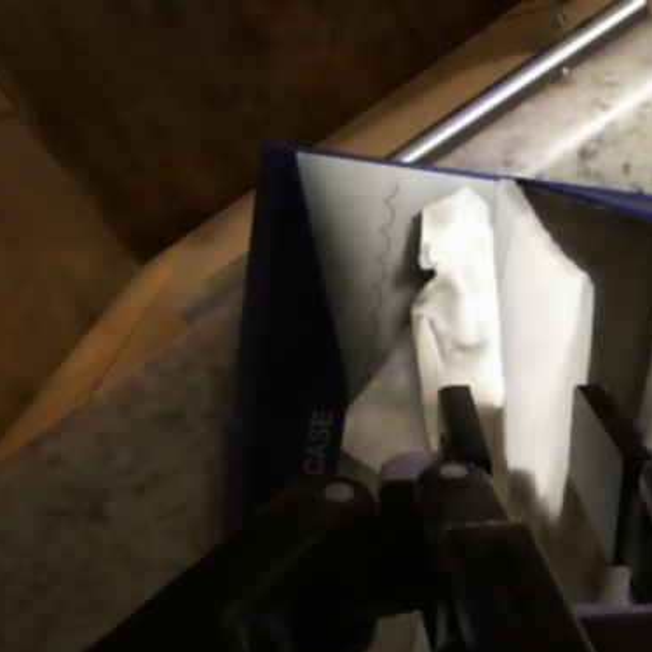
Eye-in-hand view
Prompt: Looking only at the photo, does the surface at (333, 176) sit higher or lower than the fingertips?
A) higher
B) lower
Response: A) higher

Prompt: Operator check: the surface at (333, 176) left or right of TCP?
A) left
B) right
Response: A) left

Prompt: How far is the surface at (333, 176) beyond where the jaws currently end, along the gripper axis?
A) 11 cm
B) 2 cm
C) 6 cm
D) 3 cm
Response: C) 6 cm

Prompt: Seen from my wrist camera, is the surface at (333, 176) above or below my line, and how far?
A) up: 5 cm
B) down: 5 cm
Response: A) up: 5 cm

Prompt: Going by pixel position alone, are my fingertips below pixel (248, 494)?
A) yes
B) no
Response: B) no

